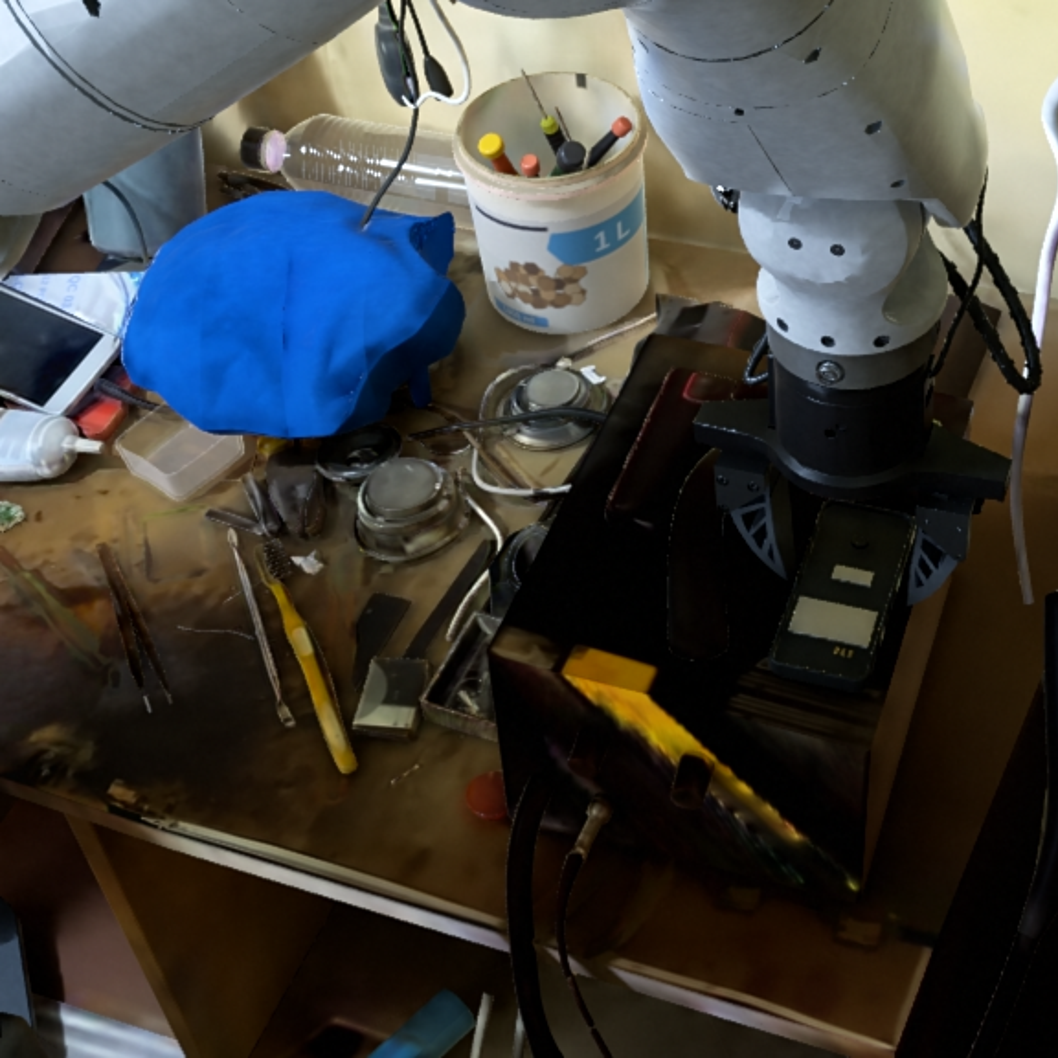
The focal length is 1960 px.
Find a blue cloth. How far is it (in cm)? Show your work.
Pixel: (322, 362)
Edges: (127, 315), (466, 315)
Size in the image = 466 - 127 = 339 px
Physical size ≈ 21.2 cm
Depth = focal length × physical size / size in the image = 1960 × 21.2 / 339 = 122.6 cm
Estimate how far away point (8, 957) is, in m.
1.828
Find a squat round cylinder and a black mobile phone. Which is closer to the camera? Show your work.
Squat round cylinder: pixel (403, 531), depth ≈ 119.7 cm
Black mobile phone: pixel (842, 603), depth ≈ 97.5 cm
Depths: 97.5 < 119.7
Answer: black mobile phone
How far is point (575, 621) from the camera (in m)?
0.983
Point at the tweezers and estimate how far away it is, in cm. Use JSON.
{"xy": [114, 583], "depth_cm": 120.2}
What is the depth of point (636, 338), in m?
1.339
